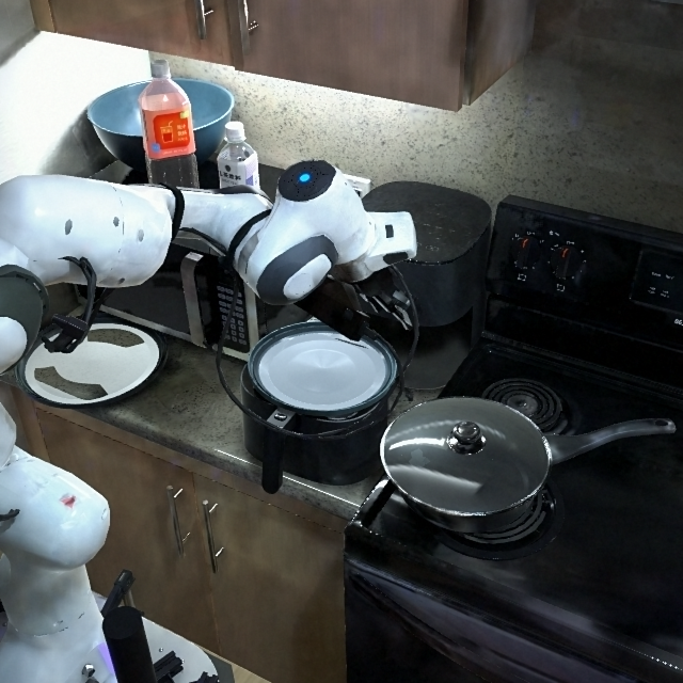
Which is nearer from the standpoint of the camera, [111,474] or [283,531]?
[283,531]

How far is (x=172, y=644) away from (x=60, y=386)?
621 mm

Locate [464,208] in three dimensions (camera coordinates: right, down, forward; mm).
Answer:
(231, -249, 1697)

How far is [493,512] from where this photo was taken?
51.75 inches

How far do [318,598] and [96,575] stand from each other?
27.52 inches

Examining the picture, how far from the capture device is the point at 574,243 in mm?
1577

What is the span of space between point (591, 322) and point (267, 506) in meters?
0.69

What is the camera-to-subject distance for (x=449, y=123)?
5.602 ft

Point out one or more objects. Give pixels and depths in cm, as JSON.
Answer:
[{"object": "large plastic bottle", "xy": [178, 137], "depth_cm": 158.4}, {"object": "round cookware", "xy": [495, 470], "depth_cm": 135.9}, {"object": "frying pan", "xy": [653, 426], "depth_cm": 141.6}]

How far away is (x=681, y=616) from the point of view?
126.7cm

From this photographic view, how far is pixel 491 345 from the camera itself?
68.62 inches

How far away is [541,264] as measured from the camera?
1617 millimetres

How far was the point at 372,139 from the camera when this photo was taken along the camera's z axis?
1.81 meters

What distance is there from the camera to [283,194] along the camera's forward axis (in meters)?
1.07

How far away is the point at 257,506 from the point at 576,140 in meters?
0.88

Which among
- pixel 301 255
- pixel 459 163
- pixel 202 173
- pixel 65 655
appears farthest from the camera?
pixel 202 173

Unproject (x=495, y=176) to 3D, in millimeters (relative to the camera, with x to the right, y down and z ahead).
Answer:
(293, -314, 1721)

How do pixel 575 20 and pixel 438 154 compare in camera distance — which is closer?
pixel 575 20
